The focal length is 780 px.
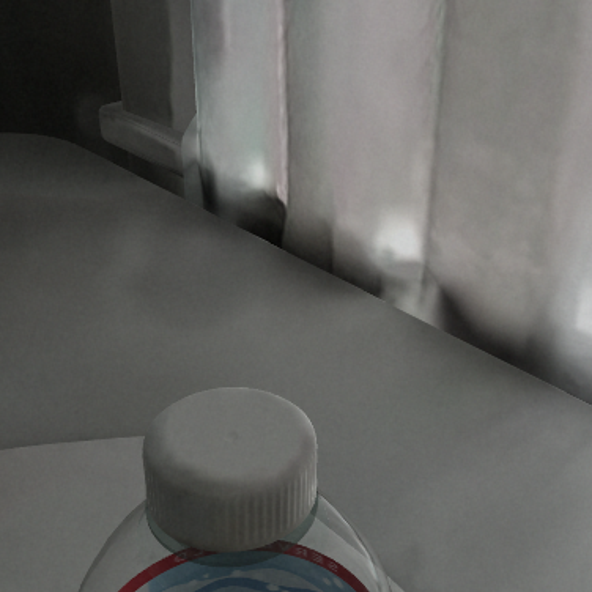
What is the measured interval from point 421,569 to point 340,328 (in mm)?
201

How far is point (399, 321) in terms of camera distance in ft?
1.705

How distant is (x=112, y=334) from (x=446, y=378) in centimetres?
20.7

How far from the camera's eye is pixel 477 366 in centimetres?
47.8

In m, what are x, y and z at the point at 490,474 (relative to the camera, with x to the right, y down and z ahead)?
(0.102, 0.094, 0.394)

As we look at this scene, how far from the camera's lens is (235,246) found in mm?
605

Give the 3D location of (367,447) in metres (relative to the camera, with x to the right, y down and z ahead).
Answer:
(0.039, 0.082, 0.411)

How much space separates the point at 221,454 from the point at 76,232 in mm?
523

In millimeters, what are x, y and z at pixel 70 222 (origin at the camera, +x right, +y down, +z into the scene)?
(-168, -52, 629)

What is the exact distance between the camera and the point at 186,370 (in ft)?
1.538

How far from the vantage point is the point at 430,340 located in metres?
0.501

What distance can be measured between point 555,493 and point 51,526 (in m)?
0.242

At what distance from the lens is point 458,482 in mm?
389

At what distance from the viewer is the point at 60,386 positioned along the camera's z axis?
1.490ft

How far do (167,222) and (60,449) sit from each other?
26.7 cm

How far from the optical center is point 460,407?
1.451ft

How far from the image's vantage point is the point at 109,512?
35.7 centimetres

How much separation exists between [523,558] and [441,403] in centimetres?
11.8
